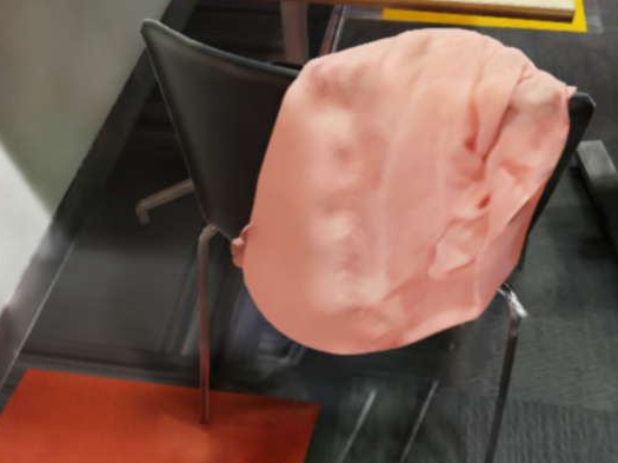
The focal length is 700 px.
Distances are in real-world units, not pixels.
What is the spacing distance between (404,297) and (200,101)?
297 mm

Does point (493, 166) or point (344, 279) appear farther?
point (344, 279)

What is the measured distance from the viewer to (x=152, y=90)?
1913mm

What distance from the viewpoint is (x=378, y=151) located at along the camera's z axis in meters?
0.603

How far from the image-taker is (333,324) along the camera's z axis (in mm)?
740

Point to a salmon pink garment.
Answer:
(354, 190)

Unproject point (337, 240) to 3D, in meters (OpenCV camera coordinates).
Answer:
(0.027, 0.009, 0.662)

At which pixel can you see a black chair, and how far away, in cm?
(225, 138), 76.3 cm

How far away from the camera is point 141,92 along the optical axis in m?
1.856

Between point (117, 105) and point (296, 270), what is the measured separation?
45.65 inches

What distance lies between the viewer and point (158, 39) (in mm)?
724

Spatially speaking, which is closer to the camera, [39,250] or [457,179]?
[457,179]

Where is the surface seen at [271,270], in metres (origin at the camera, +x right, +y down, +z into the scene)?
(-0.039, 0.041, 0.734)

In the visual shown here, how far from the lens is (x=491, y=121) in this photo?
1.944 ft

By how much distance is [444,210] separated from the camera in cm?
63.9

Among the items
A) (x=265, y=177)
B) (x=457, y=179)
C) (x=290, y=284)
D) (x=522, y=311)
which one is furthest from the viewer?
(x=522, y=311)

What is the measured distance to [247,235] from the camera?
743mm

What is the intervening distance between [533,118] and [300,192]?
219 millimetres

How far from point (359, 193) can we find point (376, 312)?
14.6 cm
